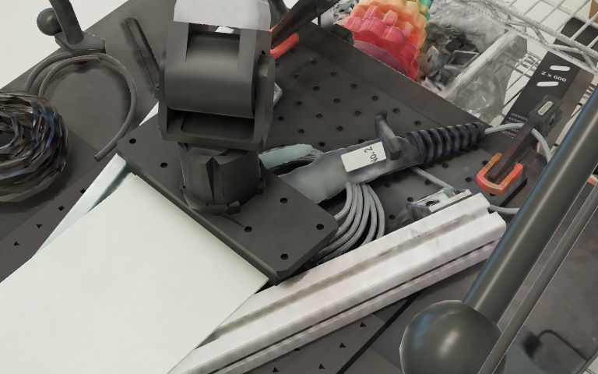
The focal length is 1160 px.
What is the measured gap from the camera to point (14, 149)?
1013mm

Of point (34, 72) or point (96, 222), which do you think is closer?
point (96, 222)

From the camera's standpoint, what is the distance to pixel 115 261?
927mm

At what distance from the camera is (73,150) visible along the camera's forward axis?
1.082 m

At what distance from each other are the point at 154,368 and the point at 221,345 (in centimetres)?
5.3

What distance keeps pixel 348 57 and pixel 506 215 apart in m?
0.243

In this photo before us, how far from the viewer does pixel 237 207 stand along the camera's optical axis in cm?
92.0

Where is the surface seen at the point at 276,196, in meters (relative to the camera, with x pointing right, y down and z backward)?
(-0.019, 0.008, -0.934)

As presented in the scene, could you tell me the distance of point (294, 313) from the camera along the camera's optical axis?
2.928 ft

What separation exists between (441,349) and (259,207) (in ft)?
1.464

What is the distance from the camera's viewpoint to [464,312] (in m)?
0.503

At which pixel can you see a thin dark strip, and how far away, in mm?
(131, 20), 1188 mm

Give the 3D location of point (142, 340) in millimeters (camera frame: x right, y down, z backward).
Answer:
(-118, 116, -878)

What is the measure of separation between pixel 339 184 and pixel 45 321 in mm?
273

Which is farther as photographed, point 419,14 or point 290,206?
point 419,14

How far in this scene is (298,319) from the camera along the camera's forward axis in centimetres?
89.0

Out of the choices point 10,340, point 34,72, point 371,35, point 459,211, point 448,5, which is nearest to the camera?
point 10,340

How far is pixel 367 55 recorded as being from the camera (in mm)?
1149
